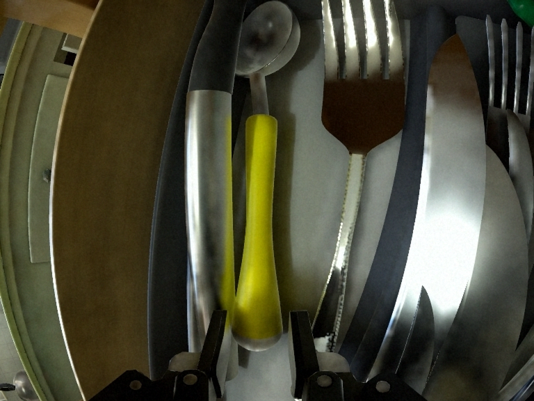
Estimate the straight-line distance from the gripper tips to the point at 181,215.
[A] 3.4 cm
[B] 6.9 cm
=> B
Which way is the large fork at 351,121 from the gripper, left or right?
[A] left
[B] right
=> B
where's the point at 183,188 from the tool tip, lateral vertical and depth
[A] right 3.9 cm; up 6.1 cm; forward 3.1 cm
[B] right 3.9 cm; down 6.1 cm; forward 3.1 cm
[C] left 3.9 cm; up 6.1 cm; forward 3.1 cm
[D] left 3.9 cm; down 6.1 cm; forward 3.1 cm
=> C
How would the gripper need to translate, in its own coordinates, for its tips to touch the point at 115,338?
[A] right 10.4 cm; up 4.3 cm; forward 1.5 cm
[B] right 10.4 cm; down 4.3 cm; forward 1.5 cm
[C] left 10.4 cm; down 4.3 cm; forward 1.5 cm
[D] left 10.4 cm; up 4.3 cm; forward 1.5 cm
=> C
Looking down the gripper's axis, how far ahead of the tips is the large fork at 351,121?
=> 1.6 cm
